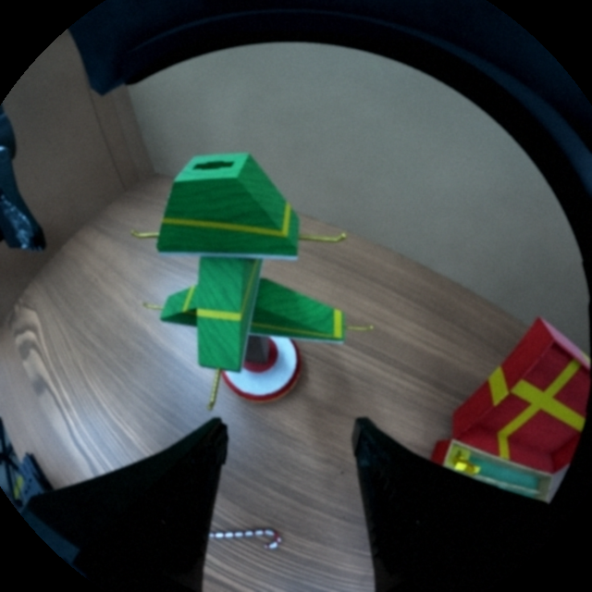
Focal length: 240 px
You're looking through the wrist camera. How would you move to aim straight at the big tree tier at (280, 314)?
0.008 meters to the left and 0.017 meters up

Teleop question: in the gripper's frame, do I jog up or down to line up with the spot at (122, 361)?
down

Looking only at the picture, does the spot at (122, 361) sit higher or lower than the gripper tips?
higher

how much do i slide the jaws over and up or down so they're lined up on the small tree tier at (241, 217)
0.022 meters to the left and 0.083 meters up

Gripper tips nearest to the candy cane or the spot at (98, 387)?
the candy cane

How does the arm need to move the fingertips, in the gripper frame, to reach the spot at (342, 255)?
0.098 meters to the right, 0.040 meters up and 0.394 meters forward

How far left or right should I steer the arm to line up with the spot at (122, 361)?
0.280 meters to the left

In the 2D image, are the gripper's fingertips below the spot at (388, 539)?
no

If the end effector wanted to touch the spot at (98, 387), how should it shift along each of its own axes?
0.322 meters to the left, 0.141 meters down and 0.178 meters forward

